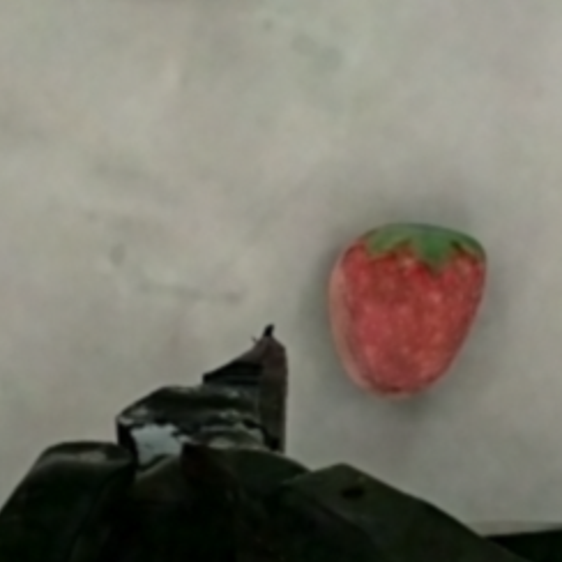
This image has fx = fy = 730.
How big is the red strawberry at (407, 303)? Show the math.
Real span: about 5.7 cm
Edges: (407, 223), (407, 397)
Span in pixels = 397 - 223 = 174 px
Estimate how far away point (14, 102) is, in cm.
25.2
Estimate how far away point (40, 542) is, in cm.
7.0
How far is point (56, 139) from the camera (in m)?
0.254
